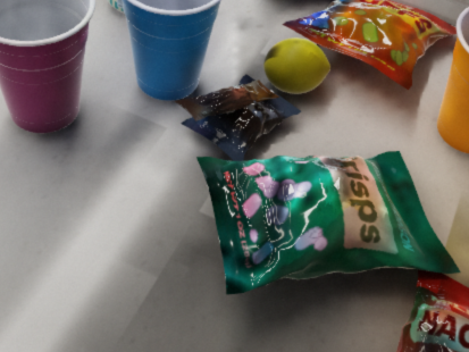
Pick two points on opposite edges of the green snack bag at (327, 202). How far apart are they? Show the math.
True span ≈ 9.1 cm
Endpoints: (323, 155), (334, 272)
Span in the image = sqrt((334 - 323)^2 + (272 - 155)^2) = 118 px
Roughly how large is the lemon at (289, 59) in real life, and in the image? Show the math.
True span ≈ 5.4 cm
Endpoints: (274, 44), (316, 86)
Span in the image = sqrt((316 - 274)^2 + (86 - 44)^2) = 59 px
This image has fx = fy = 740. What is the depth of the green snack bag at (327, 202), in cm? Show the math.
Distance = focal length * true span / span in the image = 740 * 9.1 / 118 = 57.1 cm
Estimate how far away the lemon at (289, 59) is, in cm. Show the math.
Distance = focal length * true span / span in the image = 740 * 5.4 / 59 = 67.7 cm
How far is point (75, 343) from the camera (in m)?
0.505
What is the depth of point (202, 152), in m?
0.635
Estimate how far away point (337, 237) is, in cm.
53.0
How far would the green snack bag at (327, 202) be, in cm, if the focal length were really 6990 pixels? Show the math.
Distance = focal length * true span / span in the image = 6990 * 9.1 / 118 = 539.1 cm
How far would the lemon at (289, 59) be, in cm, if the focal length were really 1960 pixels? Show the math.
Distance = focal length * true span / span in the image = 1960 * 5.4 / 59 = 179.4 cm
